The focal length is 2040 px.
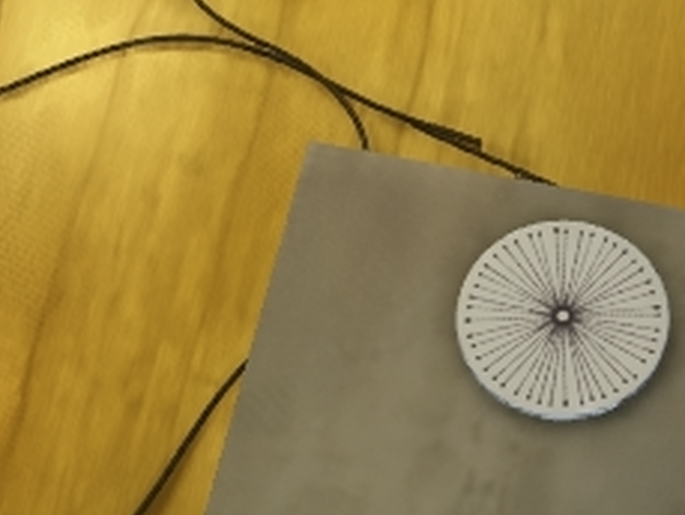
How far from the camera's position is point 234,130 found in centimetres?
192.7

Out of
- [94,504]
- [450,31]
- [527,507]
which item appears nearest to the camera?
[527,507]

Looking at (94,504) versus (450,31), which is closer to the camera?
(94,504)

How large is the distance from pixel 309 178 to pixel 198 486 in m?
0.78

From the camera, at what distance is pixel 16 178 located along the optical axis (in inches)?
75.86

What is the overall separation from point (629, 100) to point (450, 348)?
949mm

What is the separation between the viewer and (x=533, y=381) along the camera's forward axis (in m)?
0.98

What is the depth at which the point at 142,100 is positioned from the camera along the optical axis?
1.95 m

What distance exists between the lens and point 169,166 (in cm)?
191.7

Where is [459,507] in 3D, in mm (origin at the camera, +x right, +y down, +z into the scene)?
(55, 118, 962)

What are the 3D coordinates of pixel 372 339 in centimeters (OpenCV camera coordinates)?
(1.5, 4.0, 100.3)

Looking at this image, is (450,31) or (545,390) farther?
(450,31)

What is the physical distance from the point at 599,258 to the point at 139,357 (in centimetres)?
89.3

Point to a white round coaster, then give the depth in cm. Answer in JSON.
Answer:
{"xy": [596, 294], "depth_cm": 99.4}

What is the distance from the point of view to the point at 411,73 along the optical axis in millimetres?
1935

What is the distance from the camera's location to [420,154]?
1898 mm

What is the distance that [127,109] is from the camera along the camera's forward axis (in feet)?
6.39

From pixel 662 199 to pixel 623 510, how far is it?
0.93m
